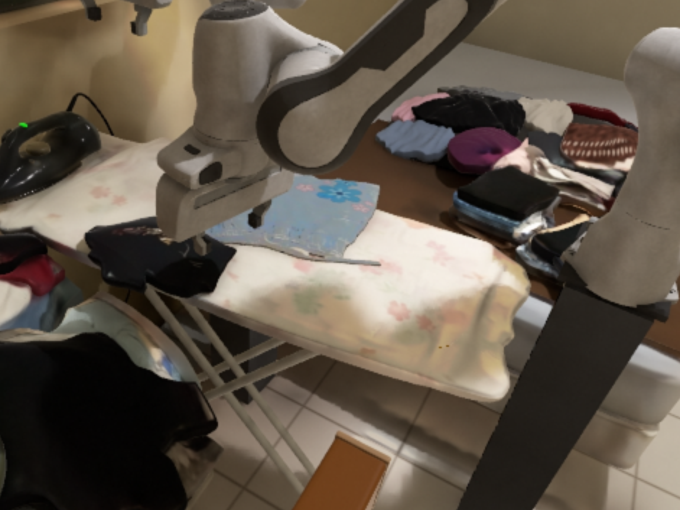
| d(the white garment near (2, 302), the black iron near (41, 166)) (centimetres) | 29.2 |
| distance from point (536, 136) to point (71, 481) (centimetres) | 155.9 |
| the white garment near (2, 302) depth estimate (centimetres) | 84.2 |
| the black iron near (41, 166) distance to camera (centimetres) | 101.0 |
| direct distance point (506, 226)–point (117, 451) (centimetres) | 101.1 |
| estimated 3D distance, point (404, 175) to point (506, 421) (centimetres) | 77.6 |
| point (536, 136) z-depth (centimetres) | 173.2 |
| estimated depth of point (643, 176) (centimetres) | 82.5 |
